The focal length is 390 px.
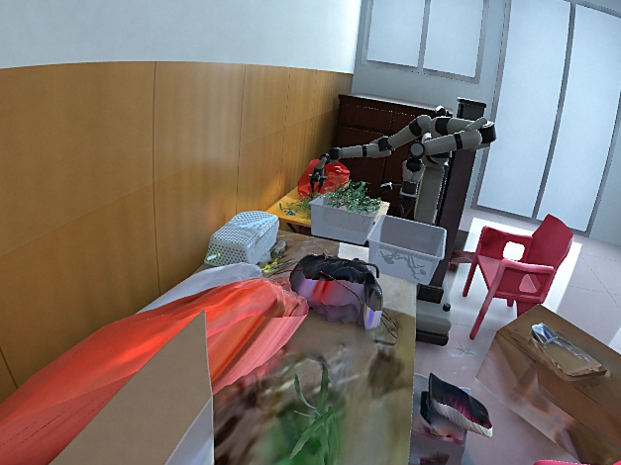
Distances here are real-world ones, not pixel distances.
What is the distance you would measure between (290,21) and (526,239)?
1.865 m

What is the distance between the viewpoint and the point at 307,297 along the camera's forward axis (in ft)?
3.851

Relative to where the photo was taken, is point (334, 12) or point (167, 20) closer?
point (167, 20)

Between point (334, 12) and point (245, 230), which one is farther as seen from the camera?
point (334, 12)

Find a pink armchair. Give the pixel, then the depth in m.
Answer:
(549,245), 1.965 m

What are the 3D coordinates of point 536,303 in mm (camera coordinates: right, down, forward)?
(1218, 397, 1818)

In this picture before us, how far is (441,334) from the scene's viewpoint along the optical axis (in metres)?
1.825

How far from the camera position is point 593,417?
1.081 m

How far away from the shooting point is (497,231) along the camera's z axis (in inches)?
84.35

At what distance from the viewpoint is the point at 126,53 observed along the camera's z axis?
787 mm

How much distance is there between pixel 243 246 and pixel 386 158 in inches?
91.87

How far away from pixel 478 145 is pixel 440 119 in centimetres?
25.4

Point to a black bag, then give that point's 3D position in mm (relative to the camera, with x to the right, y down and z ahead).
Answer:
(321, 299), at (34, 204, 1164)

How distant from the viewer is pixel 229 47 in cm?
127.6

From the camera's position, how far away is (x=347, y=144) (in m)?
3.427

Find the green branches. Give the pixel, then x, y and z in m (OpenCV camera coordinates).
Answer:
(346, 192), at (0.161, -0.180, 1.729)

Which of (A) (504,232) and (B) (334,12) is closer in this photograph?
(A) (504,232)

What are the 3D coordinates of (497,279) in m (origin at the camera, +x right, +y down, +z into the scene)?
(0.948, 0.248, 1.790)

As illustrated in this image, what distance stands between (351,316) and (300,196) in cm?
117.5

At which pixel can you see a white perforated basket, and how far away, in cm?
[240, 248], 133.2 cm

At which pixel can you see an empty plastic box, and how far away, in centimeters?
(416,241), 161.6 centimeters

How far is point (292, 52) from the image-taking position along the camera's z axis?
1.956 metres
